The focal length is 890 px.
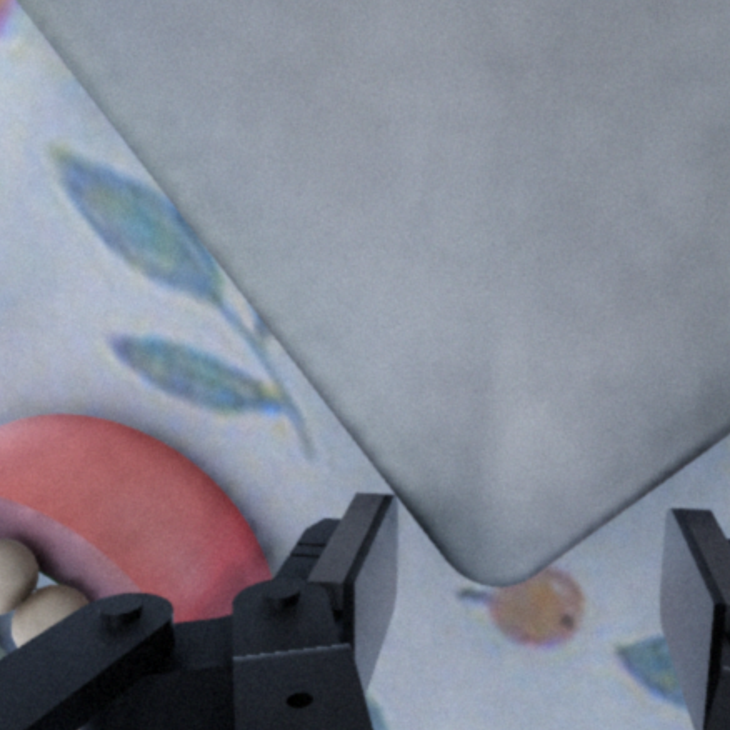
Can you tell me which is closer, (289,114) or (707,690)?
(707,690)

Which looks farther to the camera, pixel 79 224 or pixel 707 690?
pixel 79 224

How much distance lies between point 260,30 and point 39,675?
10.2 cm

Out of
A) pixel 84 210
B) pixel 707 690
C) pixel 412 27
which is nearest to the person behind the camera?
pixel 707 690

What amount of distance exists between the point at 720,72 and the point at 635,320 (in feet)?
0.122

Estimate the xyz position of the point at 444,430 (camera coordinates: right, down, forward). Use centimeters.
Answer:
(1.3, 1.1, 14.5)

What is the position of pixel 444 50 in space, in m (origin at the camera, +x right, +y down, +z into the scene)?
(0.012, -0.048, 0.136)

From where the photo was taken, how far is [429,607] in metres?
0.223

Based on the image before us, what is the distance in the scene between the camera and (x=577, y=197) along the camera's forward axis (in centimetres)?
13.1

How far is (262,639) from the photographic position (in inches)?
4.20

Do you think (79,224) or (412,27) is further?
(79,224)

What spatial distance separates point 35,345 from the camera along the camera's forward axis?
0.753ft

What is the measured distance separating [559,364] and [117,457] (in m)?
0.121

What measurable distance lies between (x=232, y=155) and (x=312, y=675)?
0.094 meters

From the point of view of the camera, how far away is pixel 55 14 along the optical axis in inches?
6.57

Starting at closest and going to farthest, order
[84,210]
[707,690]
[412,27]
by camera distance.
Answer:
[707,690]
[412,27]
[84,210]

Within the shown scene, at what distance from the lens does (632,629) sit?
0.691 feet

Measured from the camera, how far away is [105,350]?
0.743 ft

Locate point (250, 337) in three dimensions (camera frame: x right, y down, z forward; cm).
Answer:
(-2.6, -0.7, 21.4)

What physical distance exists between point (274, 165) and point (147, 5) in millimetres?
37

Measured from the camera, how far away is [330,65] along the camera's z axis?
0.144m

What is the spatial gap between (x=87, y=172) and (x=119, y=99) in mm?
51

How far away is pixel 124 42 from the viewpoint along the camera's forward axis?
0.528 ft
